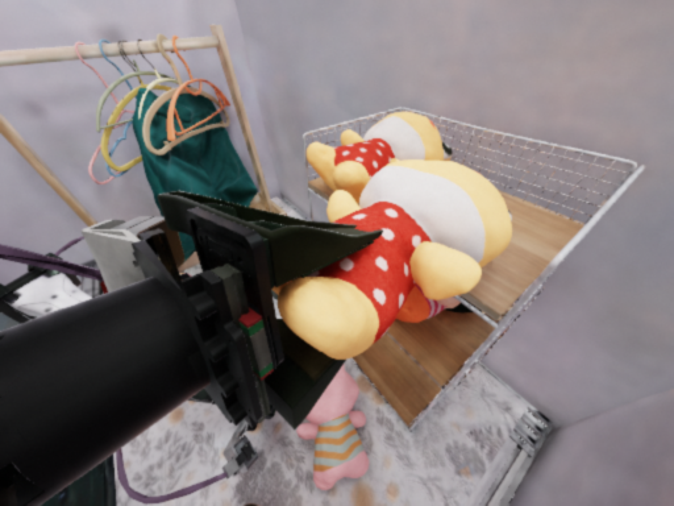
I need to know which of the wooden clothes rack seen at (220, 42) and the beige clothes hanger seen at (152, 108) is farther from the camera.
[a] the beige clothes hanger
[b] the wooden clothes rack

b

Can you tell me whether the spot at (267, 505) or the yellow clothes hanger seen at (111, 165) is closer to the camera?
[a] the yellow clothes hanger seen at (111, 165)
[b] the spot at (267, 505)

b

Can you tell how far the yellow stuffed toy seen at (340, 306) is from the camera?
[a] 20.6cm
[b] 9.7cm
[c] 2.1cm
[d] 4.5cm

b

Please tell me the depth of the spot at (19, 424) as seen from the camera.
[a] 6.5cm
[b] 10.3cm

a

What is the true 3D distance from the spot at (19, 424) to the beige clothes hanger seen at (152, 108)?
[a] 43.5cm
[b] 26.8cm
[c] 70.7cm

c

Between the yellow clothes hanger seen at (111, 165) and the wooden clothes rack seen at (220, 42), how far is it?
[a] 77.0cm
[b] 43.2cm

b

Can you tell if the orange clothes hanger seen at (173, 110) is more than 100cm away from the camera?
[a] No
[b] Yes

a

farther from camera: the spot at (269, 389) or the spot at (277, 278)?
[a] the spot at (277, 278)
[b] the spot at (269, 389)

b

